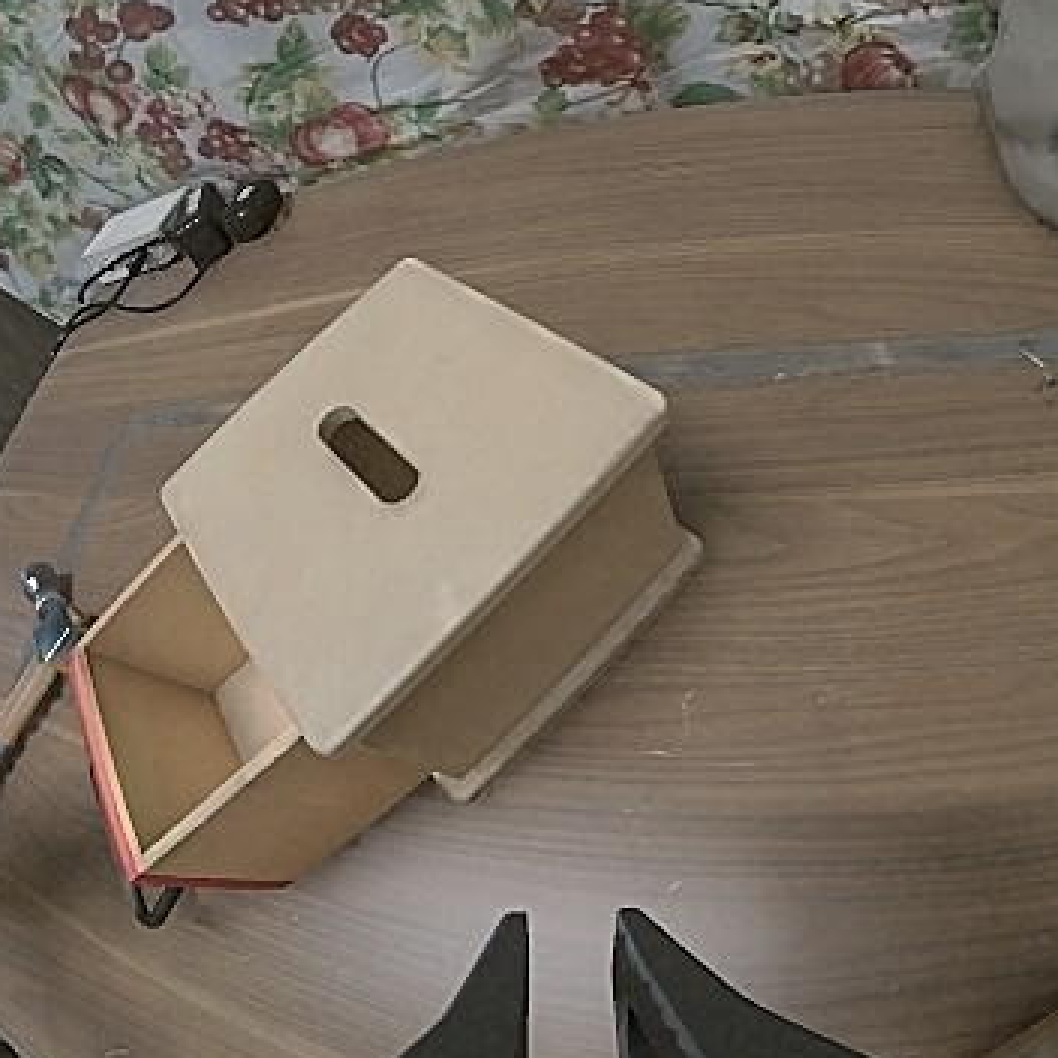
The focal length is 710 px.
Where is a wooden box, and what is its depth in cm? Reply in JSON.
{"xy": [476, 485], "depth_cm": 21.5}
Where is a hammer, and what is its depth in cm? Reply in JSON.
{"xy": [58, 626], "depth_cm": 37.4}
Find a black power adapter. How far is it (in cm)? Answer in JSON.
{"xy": [199, 211], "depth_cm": 57.1}
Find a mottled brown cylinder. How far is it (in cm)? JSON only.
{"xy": [1047, 1041], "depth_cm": 12.1}
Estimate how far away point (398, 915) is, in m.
0.246
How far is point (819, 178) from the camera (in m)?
0.402
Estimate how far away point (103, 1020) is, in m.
0.241
